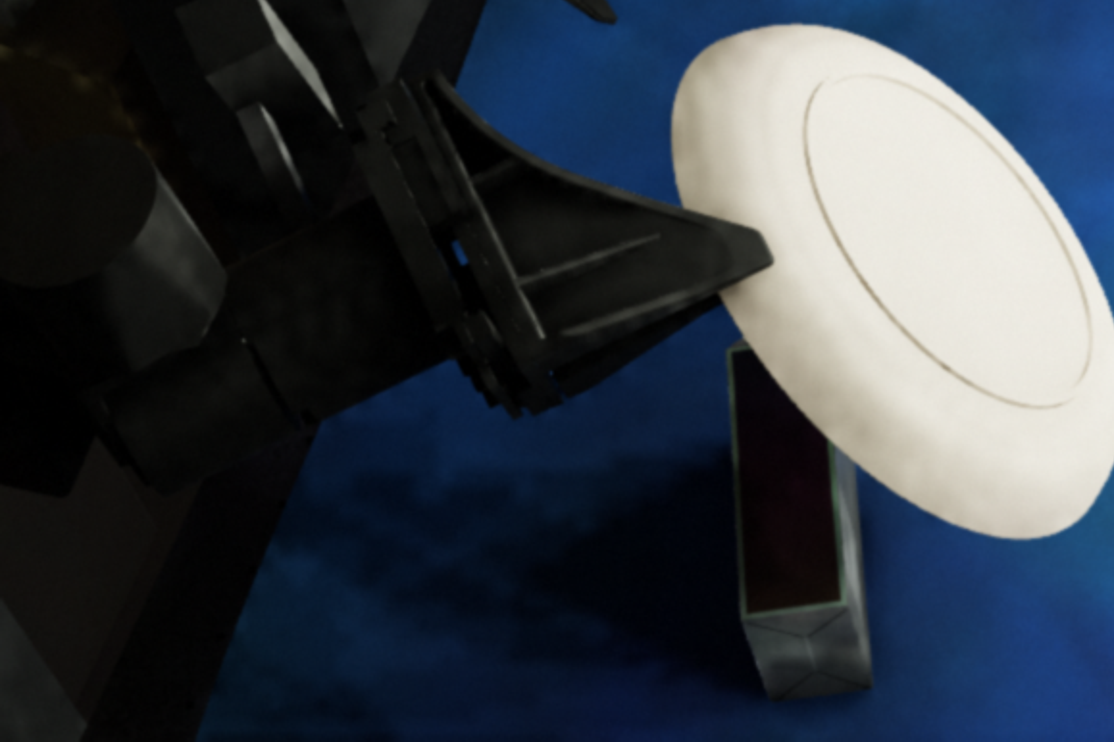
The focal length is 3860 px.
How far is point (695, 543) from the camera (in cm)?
144.5
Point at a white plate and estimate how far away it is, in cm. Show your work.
Location: (959, 400)
Edge pixels: (725, 38), (1083, 514)
Size in the image = sqrt((1083 - 725)^2 + (514 - 38)^2) = 596 px
Actual size ≈ 19.3 cm
Depth = focal length * actual size / size in the image = 3860 * 19.3 / 596 = 125.0 cm
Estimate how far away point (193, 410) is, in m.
1.19
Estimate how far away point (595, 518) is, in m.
1.46
